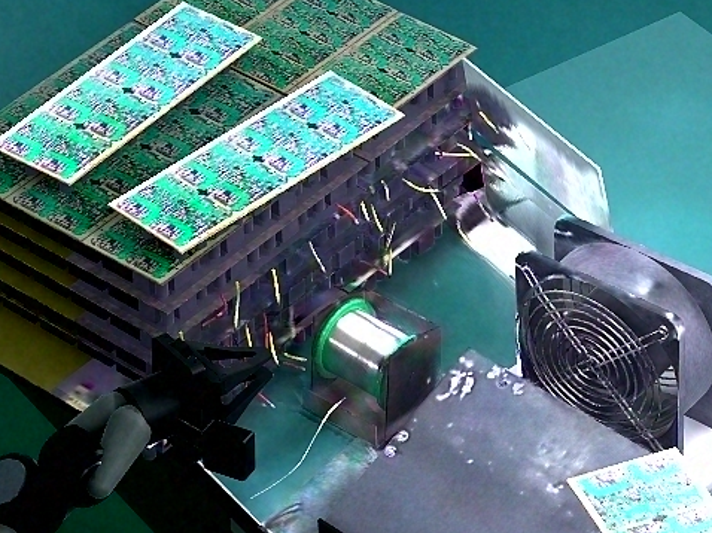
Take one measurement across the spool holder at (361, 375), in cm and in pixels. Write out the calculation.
True size: about 13.0 cm
Edge pixels: (335, 425), (399, 305)
Size in pixels = sqrt((399 - 335)^2 + (425 - 305)^2) = 136 px
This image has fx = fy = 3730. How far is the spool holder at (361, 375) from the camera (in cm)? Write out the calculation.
Depth = focal length * true size / size in pixels = 3730 * 13.0 / 136 = 356.5 cm
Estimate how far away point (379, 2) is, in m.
3.77
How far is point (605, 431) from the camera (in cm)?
336.6
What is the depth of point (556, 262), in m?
3.33
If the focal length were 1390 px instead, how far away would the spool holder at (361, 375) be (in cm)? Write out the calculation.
Depth = focal length * true size / size in pixels = 1390 * 13.0 / 136 = 132.9 cm
